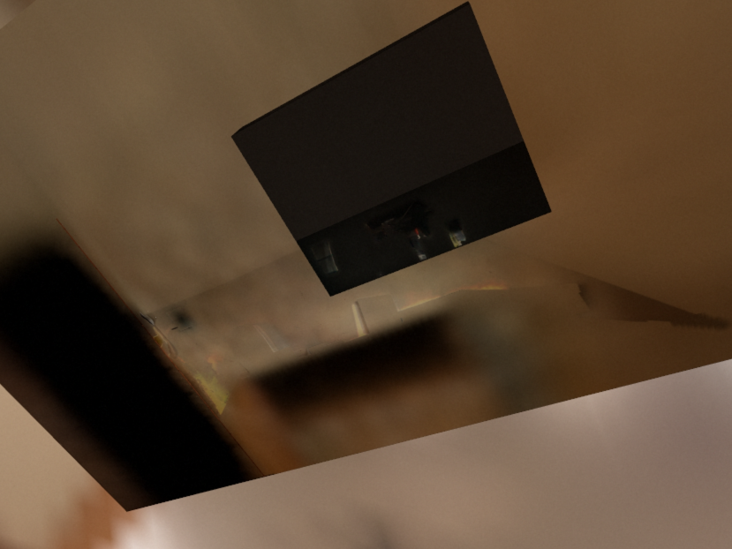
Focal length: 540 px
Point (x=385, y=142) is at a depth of 206 centimeters.
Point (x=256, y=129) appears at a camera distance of 208 centimeters.
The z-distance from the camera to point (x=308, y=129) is 206 centimeters.
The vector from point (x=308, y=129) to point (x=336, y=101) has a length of 15 centimeters.
